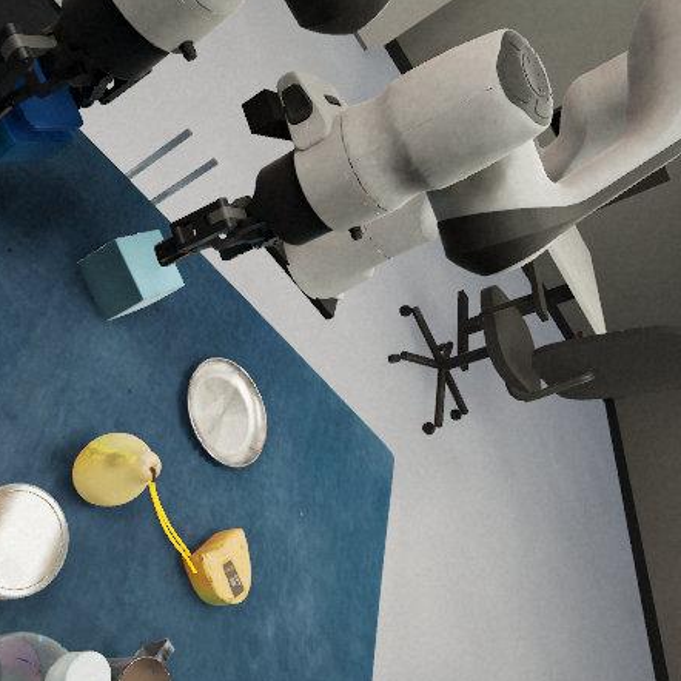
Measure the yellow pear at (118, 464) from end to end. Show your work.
Actual size ≈ 7.5 cm
Endpoints: (80, 496), (145, 443)
Size in the image = √((145 − 80)² + (496 − 443)²) = 84 px
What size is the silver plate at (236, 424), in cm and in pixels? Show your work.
Actual size ≈ 13.4 cm
Endpoints: (227, 359), (227, 464)
Size in the image = 464 − 359 = 105 px
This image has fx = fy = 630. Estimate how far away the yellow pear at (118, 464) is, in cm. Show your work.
Depth = focal length × actual size / size in the image = 630 × 7.5 / 84 = 56.2 cm
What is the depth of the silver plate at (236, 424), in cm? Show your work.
Depth = focal length × actual size / size in the image = 630 × 13.4 / 105 = 80.4 cm
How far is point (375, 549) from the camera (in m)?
0.960
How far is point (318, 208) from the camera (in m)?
0.499
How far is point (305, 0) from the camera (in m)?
0.474
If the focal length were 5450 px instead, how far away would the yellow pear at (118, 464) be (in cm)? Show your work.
Depth = focal length × actual size / size in the image = 5450 × 7.5 / 84 = 486.6 cm
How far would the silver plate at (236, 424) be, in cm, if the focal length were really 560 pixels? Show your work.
Depth = focal length × actual size / size in the image = 560 × 13.4 / 105 = 71.5 cm
